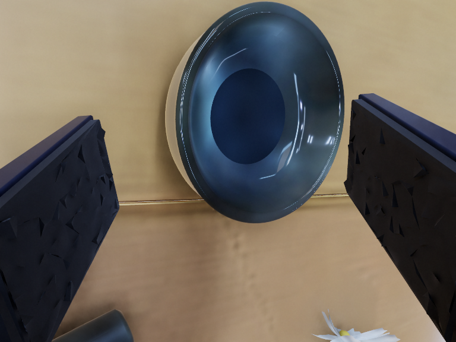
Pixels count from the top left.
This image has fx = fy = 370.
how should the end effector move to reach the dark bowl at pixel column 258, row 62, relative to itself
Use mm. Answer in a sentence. To land the fingertips on the dark bowl, translate the gripper 15 mm to the right, 12 mm up and 87 mm forward.
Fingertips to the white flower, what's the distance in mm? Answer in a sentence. The Euclidean distance from the gripper fingertips to the white flower is 187 mm.
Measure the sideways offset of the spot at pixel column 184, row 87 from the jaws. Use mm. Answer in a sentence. The horizontal offset in the image from the tool tip to the spot at pixel column 184, row 87 is 15 mm to the left.
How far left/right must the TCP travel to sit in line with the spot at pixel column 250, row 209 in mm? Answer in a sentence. Centering the tool tip on the spot at pixel column 250, row 209 calls for a sideways translation of 10 mm to the right.
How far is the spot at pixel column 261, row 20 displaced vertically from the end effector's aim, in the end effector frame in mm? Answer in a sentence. The vertical component of the spot at pixel column 261, row 20's offset from the gripper axis, in the wrist image, is 30 mm up.
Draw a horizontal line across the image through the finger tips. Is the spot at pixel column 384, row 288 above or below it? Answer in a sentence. In the image, the spot at pixel column 384, row 288 is below the finger tips.
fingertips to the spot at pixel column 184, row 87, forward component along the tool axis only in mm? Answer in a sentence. The forward offset of the spot at pixel column 184, row 87 from the gripper's fingertips along the approach axis is 44 mm.
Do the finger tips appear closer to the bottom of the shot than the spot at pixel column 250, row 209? No.
